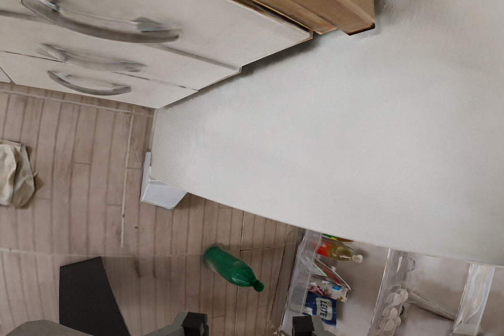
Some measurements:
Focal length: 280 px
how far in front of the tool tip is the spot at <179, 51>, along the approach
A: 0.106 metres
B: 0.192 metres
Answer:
B
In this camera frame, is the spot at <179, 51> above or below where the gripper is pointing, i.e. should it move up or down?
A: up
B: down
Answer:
A
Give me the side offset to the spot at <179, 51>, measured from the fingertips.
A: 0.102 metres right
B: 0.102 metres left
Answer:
B
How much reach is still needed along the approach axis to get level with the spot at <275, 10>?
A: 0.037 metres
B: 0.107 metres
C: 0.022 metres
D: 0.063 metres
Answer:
B
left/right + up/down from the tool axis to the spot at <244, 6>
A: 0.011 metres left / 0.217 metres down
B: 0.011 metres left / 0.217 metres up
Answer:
B
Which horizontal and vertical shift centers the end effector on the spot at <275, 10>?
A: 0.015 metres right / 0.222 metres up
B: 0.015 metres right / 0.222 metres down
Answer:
A
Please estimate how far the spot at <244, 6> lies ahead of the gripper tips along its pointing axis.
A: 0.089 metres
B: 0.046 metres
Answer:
A
